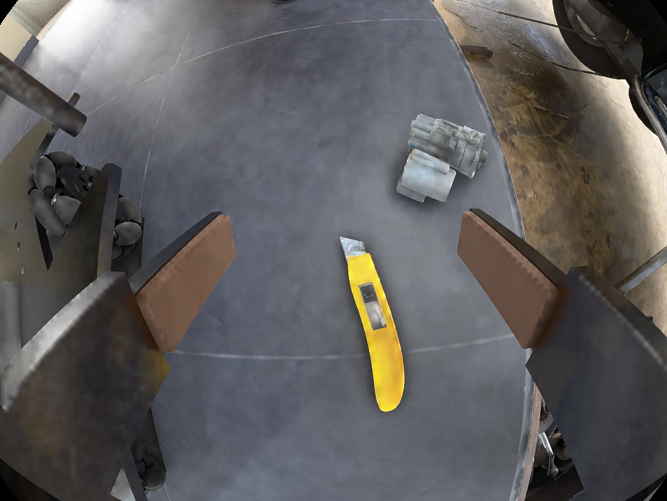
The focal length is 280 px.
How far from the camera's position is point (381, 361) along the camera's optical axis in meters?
0.202

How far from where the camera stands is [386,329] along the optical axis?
0.675 feet

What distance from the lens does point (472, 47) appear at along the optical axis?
43.3cm

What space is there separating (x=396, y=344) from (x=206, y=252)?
0.173 m

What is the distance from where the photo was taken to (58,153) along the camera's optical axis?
0.520ft

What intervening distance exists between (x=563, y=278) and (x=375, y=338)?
0.574ft

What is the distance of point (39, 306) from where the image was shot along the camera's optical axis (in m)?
0.116

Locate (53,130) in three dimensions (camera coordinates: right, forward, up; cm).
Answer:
(-28.8, 16.0, 12.4)

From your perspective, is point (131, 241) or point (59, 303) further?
point (131, 241)

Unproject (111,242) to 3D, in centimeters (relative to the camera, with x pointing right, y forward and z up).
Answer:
(-12.6, 12.2, 0.4)

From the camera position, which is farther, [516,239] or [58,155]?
[58,155]

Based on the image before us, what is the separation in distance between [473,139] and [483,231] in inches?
6.17

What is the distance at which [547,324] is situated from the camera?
0.043 metres

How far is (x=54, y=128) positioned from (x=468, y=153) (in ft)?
1.302

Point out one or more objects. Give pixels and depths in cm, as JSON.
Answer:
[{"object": "dark wooden stick", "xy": [479, 53], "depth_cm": 43.2}, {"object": "grey metal carburetor", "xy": [447, 144], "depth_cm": 19.8}, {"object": "yellow utility knife", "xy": [372, 297], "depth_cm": 20.9}]

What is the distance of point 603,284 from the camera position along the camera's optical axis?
31 millimetres

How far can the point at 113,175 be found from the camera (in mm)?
124

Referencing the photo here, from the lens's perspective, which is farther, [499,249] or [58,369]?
[499,249]
